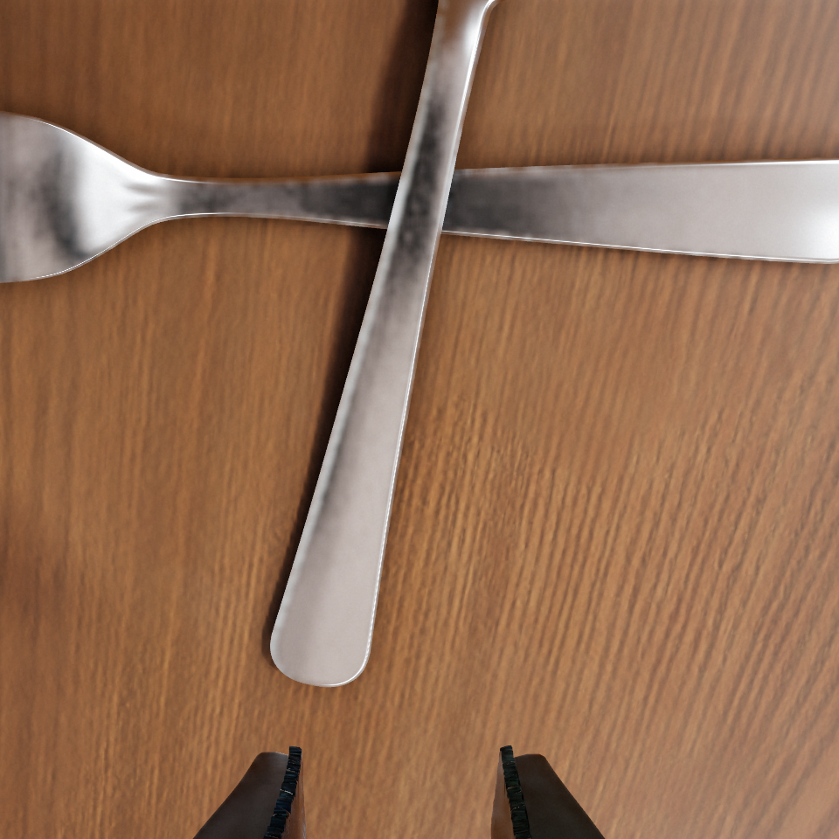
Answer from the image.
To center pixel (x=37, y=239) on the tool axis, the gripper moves 56 millimetres to the left and 41 millimetres up.
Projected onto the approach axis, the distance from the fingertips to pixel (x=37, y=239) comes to 77 millimetres.
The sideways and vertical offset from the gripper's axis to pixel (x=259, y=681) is 30 millimetres to the left and 51 millimetres down.
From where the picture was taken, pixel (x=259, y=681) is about 194 millimetres away.
